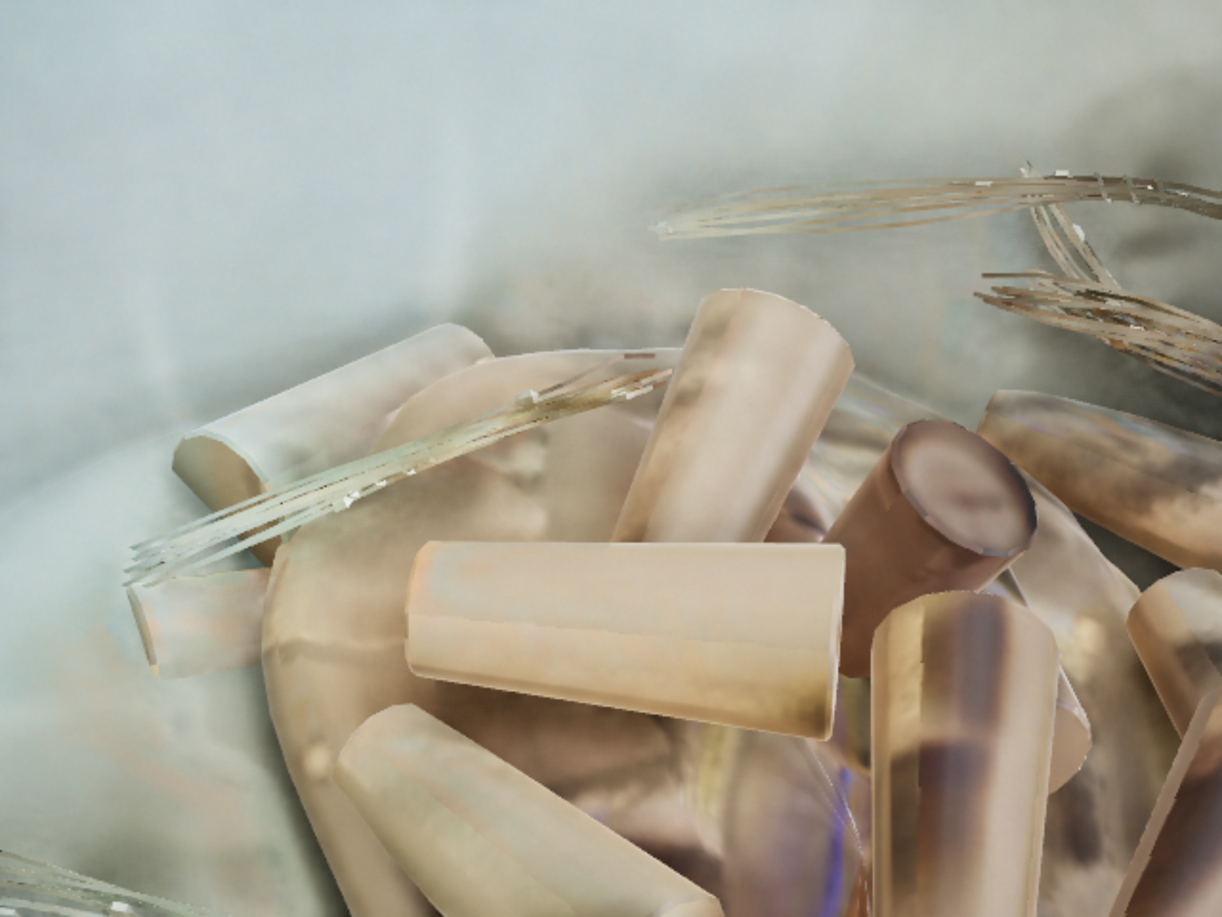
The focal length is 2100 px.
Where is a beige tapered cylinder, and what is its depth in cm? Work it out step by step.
Pixel: (764, 619)
Edge pixels: (404, 614), (839, 643)
Size in the image = sqrt((839 - 404)^2 + (643 - 614)^2) = 436 px
True size: about 4.8 cm
Depth = focal length * true size / size in the image = 2100 * 4.8 / 436 = 23.1 cm
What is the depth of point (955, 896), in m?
0.211
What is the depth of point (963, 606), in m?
0.236
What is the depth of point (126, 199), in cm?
27.8
